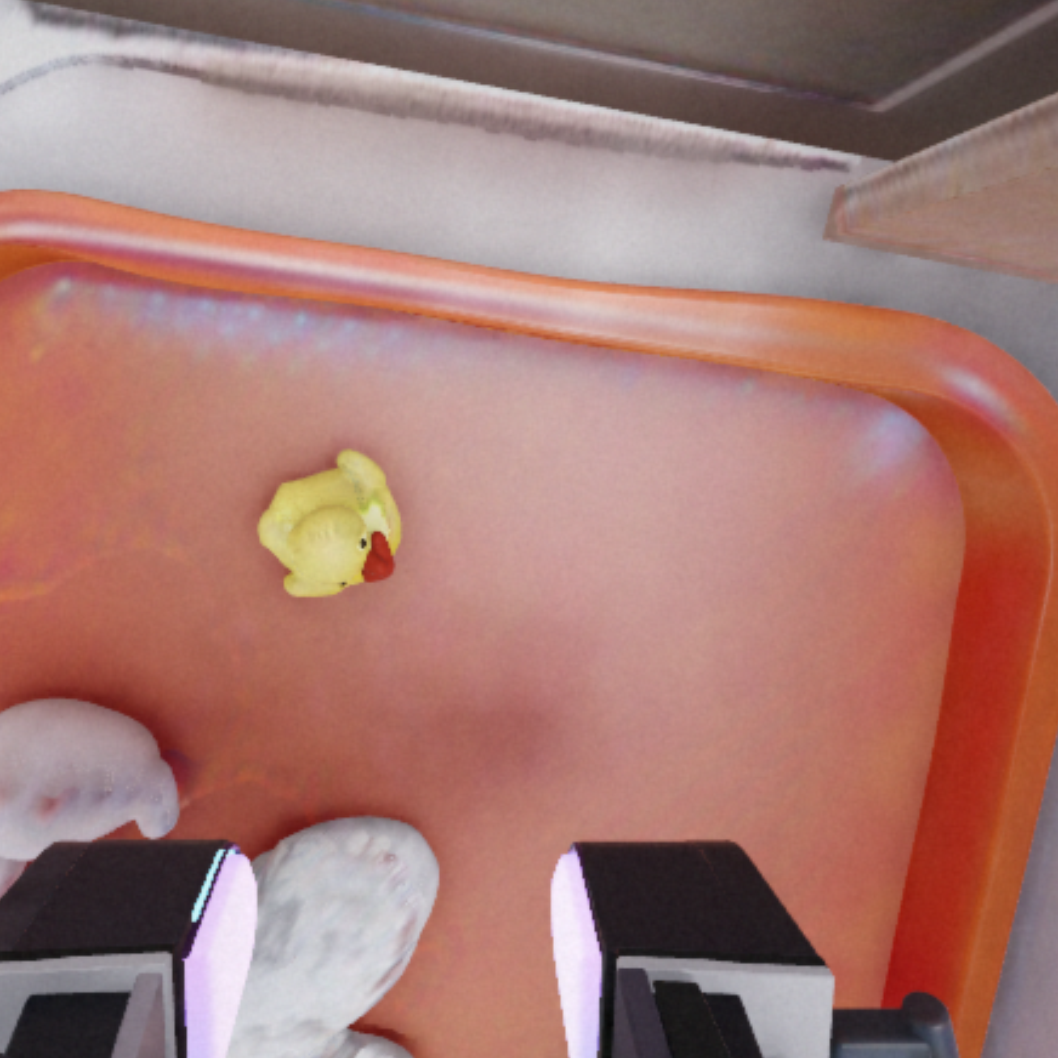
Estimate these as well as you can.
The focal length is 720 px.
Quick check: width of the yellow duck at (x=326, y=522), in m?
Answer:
About 0.029 metres.
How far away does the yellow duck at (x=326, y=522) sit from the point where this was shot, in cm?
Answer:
About 14.9 centimetres.
